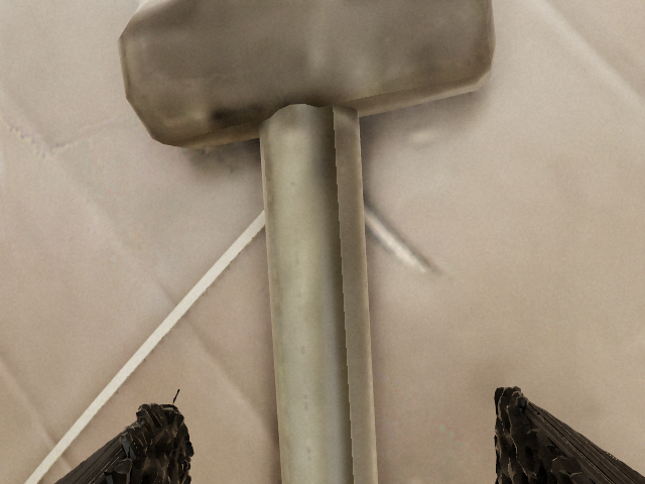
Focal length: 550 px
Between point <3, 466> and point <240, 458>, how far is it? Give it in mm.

It comes to 106 mm.

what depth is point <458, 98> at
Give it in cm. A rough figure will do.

Roughly 16 cm.

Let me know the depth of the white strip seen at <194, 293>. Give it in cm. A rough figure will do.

It's 19 cm away.

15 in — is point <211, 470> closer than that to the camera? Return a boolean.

True

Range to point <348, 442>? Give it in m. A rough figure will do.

That's 0.15 m.

